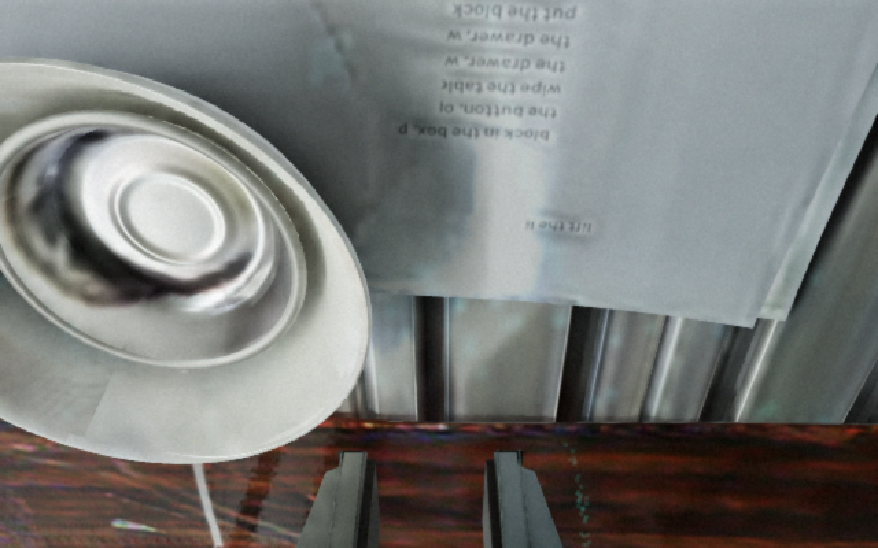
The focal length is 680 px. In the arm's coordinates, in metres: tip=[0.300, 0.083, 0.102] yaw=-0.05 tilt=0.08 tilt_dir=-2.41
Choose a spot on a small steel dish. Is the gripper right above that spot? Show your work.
Small steel dish: pixel (80, 234)
Where the gripper would land: (444, 300)
Error right in the picture ≈ -0.081 m
Error up in the picture ≈ 0.024 m
Picture right, in the arm's axes = (cos(yaw), sin(yaw)) = (cos(-0.05), sin(-0.05)) = (0.999, -0.050)
Picture up, in the arm's axes = (-sin(yaw), cos(yaw)) = (0.050, 0.999)
Move = error right · picture right + error up · picture up = -0.081 · (0.999, -0.050) + 0.024 · (0.050, 0.999) = (-0.080, 0.028) m
Target = tip + move = (0.300, 0.083) + (-0.080, 0.028) = (0.220, 0.111) m
Length of the move = √((-0.080)² + 0.028²) = 0.085 m
Lined up (within 0.02 m)? 0.085 ≥ 0.02, so no
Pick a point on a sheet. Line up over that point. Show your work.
Sheet: pixel (853, 143)
Where the gripper would land: (444, 300)
Error right in the picture ≈ 0.082 m
Error up in the picture ≈ 0.048 m
Picture right, in the arm's axes = (cos(yaw), sin(yaw)) = (cos(-0.05), sin(-0.05)) = (0.999, -0.050)
Picture up, in the arm's axes = (-sin(yaw), cos(yaw)) = (0.050, 0.999)
Move = error right · picture right + error up · picture up = 0.082 · (0.999, -0.050) + 0.048 · (0.050, 0.999) = (0.084, 0.044) m
Target = tip + move = (0.300, 0.083) + (0.084, 0.044) = (0.384, 0.127) m
Length of the move = √(0.084² + 0.044²) = 0.095 m
Lined up already (within 0.02 m)? 0.095 ≥ 0.02, so no
